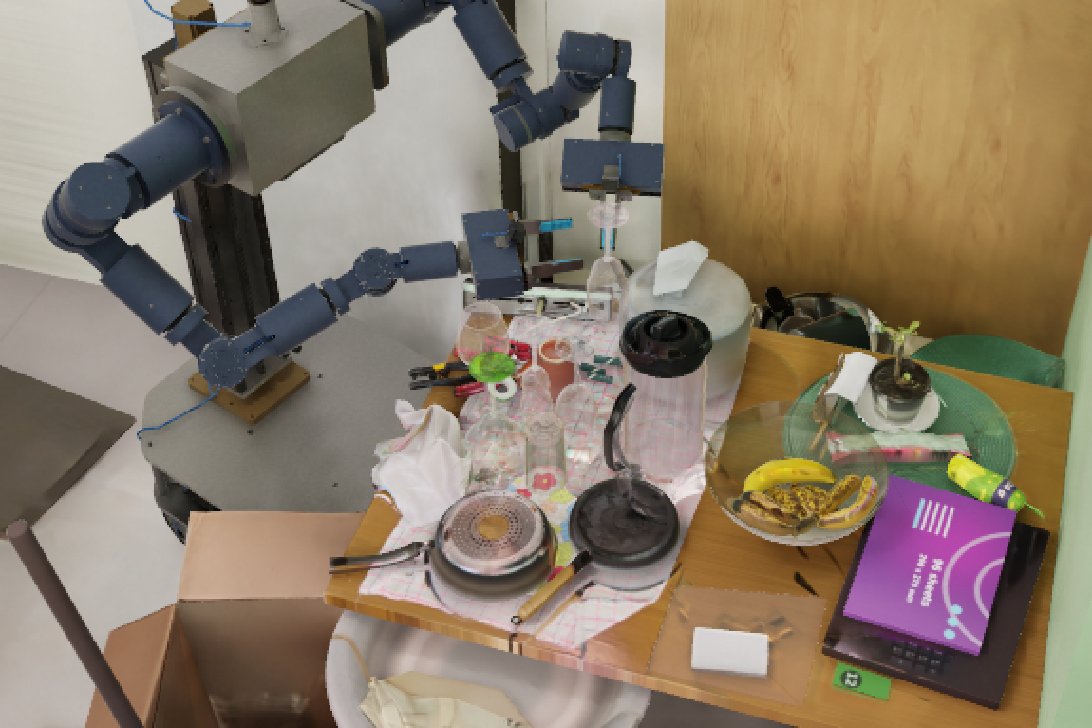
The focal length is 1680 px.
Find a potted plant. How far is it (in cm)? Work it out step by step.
Location: (901, 388)
Opposite edges: (870, 377), (926, 371)
Size in the image = √((926 - 870)² + (377 - 371)²) = 56 px
Actual size ≈ 9.7 cm
Distance = focal length × actual size / size in the image = 1680 × 9.7 / 56 = 291.0 cm
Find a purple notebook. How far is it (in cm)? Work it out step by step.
Location: (920, 531)
Opposite edges: (866, 545), (996, 583)
Size in the image = √((996 - 866)² + (583 - 545)²) = 135 px
Actual size ≈ 20.6 cm
Distance = focal length × actual size / size in the image = 1680 × 20.6 / 135 = 256.4 cm
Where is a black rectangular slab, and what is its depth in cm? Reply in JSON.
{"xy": [948, 662], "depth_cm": 248.4}
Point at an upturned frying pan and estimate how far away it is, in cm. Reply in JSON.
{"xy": [481, 557], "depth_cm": 258.2}
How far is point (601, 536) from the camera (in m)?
2.644
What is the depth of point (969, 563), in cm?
260.8
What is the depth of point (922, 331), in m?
3.551
